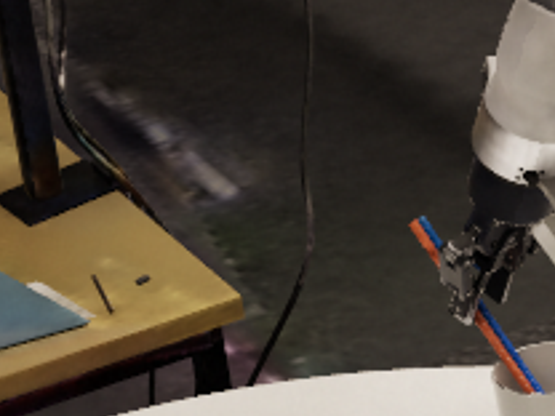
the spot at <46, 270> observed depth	15 ft
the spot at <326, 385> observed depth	14 ft
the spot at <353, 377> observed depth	14 ft
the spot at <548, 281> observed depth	20 ft
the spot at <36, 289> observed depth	15 ft
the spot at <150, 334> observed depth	15 ft
